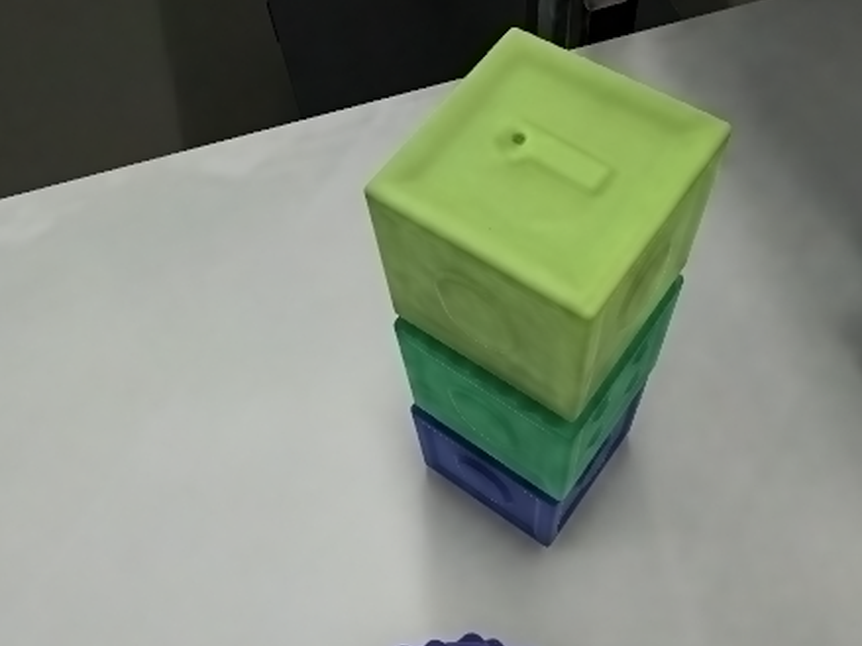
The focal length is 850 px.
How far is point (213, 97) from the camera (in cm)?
140.5
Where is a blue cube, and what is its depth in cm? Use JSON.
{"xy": [450, 446], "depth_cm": 27.4}
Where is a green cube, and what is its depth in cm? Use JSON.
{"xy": [482, 417], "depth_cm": 22.9}
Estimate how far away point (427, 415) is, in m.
0.262
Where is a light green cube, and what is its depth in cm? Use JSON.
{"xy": [570, 148], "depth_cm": 17.2}
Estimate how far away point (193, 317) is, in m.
0.348
